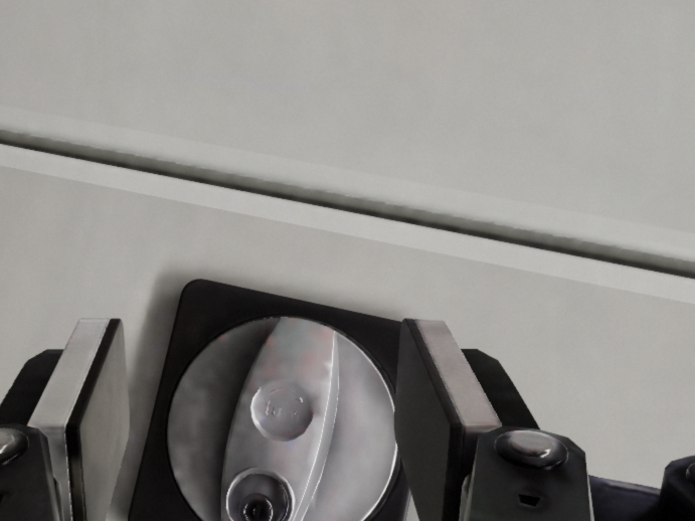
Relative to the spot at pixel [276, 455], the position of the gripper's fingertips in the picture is higher.
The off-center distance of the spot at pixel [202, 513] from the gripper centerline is 1.7 cm to the left.
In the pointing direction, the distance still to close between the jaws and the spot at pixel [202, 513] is 10.3 cm.
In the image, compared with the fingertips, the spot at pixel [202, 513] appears lower.
